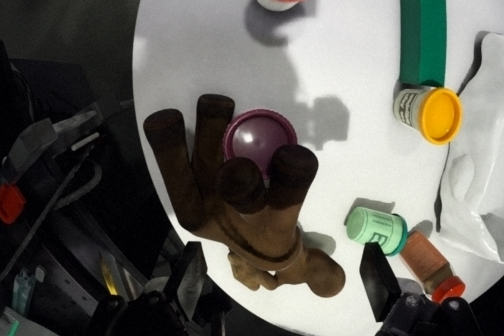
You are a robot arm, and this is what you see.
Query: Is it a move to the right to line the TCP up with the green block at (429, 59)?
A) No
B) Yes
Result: B
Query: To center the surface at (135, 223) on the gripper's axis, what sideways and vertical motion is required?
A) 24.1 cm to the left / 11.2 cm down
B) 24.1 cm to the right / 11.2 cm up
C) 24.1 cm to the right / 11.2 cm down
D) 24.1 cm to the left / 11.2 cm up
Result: A
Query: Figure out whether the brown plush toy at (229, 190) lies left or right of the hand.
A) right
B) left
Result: B
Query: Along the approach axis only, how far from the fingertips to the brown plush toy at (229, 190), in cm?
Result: 1.4 cm
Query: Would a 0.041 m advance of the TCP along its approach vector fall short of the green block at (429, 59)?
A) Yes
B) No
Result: A
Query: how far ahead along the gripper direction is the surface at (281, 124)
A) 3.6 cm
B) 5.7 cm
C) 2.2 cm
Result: B
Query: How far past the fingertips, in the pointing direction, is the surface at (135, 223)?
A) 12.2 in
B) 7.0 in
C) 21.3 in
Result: B
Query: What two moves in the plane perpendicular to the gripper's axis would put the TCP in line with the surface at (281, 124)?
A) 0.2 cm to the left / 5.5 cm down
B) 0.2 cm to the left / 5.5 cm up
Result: B
